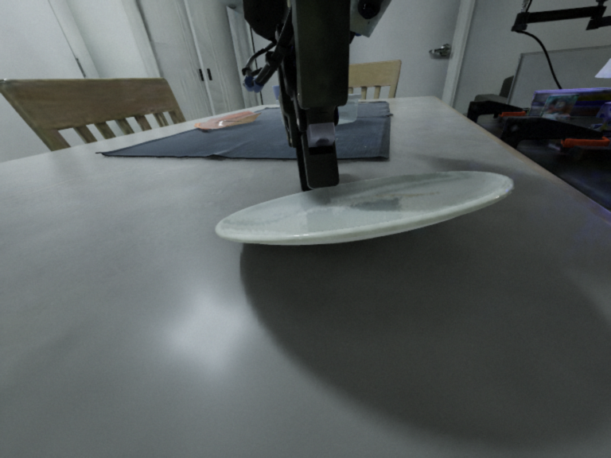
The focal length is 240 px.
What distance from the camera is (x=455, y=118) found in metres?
0.462

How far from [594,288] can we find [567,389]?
0.186ft

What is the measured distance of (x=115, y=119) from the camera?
25.07 inches

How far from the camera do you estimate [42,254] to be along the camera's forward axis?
0.150 meters

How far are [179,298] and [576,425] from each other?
13.7 centimetres

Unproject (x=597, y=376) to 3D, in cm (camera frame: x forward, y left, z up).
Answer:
(7.1, -8.6, -4.4)

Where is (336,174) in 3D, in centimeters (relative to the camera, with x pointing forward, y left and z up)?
(16.5, -2.1, 3.7)

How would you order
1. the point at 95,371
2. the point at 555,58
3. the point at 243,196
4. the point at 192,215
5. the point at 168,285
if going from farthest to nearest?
1. the point at 555,58
2. the point at 243,196
3. the point at 192,215
4. the point at 168,285
5. the point at 95,371

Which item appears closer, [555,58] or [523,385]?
[523,385]

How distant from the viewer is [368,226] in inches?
2.61

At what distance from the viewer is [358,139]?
0.354m

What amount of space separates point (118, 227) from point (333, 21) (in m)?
0.188

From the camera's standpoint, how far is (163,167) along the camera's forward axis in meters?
0.308

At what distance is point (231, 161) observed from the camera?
0.311 m

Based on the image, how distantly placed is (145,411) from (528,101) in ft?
6.834

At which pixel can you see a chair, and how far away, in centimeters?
[77,104], 55.5 centimeters

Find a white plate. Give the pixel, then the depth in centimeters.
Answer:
[362, 198], 16.5 centimeters

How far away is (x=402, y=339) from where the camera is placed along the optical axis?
0.086 meters

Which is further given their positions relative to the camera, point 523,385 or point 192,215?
point 192,215
